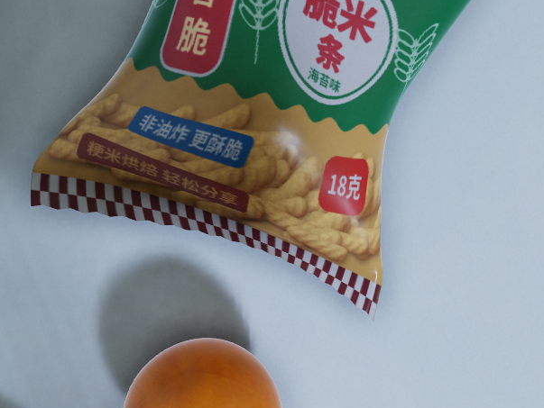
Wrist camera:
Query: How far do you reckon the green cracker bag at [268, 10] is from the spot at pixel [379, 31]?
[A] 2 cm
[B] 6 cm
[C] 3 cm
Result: [C] 3 cm
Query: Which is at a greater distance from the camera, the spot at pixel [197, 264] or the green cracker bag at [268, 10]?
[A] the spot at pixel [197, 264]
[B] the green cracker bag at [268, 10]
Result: [A] the spot at pixel [197, 264]
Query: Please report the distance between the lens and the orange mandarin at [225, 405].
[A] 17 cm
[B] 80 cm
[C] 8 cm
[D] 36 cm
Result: [A] 17 cm
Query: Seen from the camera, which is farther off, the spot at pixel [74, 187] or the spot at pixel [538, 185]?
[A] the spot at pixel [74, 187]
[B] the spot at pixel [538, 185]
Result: [B] the spot at pixel [538, 185]
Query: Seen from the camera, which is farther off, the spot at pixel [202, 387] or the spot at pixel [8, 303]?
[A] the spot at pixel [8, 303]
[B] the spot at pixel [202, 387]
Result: [A] the spot at pixel [8, 303]
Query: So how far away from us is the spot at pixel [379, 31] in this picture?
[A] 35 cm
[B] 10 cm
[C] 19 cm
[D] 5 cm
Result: [C] 19 cm
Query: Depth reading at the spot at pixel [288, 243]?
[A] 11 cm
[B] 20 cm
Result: [B] 20 cm
